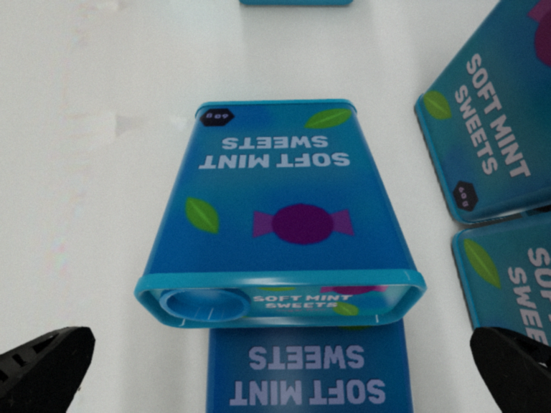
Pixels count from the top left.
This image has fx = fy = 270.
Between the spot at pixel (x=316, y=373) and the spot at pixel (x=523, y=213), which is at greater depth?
the spot at pixel (x=523, y=213)
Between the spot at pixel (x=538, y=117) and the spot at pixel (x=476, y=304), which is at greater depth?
the spot at pixel (x=476, y=304)
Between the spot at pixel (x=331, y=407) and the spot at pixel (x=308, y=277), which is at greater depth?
the spot at pixel (x=331, y=407)
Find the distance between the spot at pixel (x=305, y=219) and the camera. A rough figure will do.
around 9 cm
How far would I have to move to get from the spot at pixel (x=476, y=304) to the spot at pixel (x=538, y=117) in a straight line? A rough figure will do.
around 9 cm
